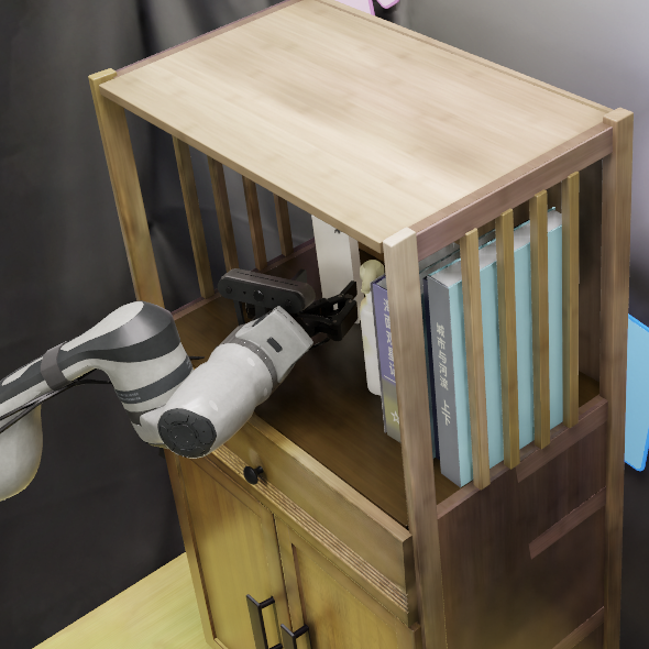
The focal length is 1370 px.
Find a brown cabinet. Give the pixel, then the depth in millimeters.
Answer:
(419,574), 1591 millimeters

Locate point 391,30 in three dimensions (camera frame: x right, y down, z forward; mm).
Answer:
(85, -375, 1733)

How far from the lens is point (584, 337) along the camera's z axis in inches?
67.60

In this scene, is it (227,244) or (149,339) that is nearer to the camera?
(149,339)

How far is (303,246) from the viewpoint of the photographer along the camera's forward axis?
205.3 cm

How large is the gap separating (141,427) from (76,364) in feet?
0.357

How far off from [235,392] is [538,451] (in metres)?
0.369

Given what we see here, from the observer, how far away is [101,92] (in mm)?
1691

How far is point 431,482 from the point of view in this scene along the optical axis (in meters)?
1.530

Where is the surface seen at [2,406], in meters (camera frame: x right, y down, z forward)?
(-0.389, 0.099, 1.669)

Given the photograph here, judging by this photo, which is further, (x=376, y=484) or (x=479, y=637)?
(x=479, y=637)

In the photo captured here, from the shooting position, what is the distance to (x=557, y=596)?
5.998ft

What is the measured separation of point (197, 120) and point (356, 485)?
0.467 metres

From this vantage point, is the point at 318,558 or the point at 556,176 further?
the point at 318,558

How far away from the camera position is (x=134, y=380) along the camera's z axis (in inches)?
64.20

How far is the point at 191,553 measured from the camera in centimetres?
215.4

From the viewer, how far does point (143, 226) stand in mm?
1833

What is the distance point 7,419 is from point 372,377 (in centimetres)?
45.3
